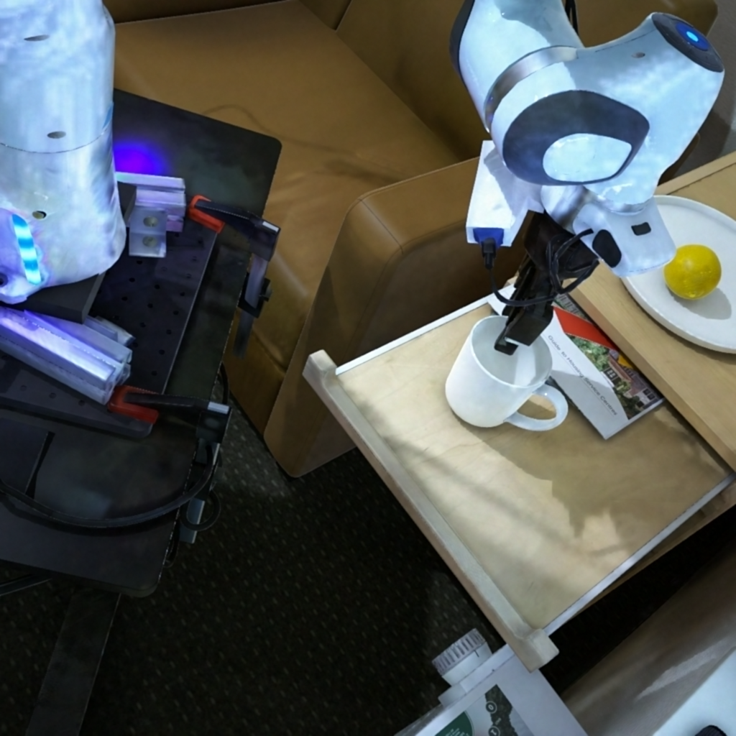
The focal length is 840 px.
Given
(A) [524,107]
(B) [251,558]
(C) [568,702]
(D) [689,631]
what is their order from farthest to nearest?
(B) [251,558]
(C) [568,702]
(D) [689,631]
(A) [524,107]

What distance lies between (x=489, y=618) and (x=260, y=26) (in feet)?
4.220

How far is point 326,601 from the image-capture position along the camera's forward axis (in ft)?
4.845

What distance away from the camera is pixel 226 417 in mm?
740

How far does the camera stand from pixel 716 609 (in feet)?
3.853

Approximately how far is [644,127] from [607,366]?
43.4 cm

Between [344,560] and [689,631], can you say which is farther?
[344,560]

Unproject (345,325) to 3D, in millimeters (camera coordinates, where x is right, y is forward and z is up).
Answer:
(-32, 1180, 60)

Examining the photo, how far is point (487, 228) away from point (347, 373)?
268 mm

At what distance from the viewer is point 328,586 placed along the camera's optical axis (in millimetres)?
1494

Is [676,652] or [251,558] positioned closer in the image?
[676,652]

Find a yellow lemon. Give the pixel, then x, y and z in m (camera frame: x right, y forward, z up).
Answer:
(690, 267), at (0.396, 1.030, 0.123)

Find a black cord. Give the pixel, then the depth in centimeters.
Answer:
(139, 518), 69.8 centimeters

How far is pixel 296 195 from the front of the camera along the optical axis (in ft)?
4.534

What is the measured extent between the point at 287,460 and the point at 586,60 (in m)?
0.999

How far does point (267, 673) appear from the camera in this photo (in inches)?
54.28

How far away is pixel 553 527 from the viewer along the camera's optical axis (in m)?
0.876

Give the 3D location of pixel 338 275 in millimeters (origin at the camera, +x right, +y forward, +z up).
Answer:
(-40, 1145, 126)

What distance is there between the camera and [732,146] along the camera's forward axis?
158.8cm

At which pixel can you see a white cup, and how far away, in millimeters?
(481, 381), 849 millimeters
